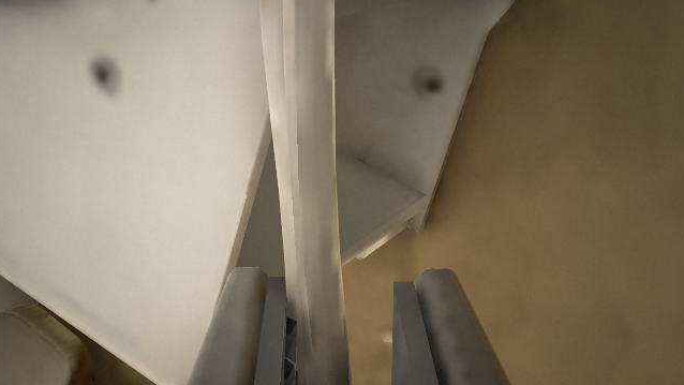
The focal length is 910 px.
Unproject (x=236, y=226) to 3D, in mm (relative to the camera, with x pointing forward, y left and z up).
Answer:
(147, 17, -6)

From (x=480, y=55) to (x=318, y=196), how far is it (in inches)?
6.21

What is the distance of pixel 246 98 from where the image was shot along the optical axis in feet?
0.454

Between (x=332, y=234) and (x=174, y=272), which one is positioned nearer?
(x=332, y=234)

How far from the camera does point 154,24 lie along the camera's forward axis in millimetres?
143

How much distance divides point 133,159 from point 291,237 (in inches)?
2.99

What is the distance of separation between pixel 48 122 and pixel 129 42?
0.026 metres

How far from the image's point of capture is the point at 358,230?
219 mm

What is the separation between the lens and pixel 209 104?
0.142 metres

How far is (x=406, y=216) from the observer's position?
0.790 ft

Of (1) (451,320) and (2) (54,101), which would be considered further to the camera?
(2) (54,101)

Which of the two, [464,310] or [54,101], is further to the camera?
[54,101]

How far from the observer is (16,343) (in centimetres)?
32.2

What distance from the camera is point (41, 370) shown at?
32.0 cm

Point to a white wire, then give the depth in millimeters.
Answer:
(301, 162), 81 millimeters

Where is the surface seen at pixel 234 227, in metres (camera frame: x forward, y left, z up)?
(0.147, 0.018, -0.006)

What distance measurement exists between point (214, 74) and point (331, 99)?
6.4 centimetres

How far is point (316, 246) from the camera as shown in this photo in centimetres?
8.3
